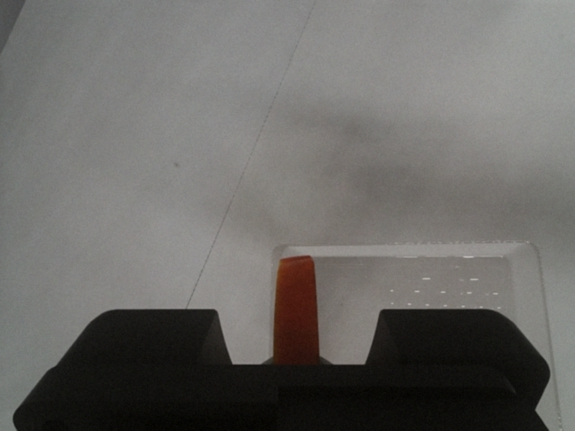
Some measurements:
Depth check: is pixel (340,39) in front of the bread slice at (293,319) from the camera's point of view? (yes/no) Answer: no
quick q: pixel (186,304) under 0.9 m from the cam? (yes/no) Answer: yes
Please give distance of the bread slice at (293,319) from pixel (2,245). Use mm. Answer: 582 mm
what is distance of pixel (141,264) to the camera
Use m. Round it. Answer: 0.40 m
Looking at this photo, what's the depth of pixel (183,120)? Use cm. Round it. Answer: 42 cm
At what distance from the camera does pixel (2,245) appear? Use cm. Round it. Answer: 51 cm
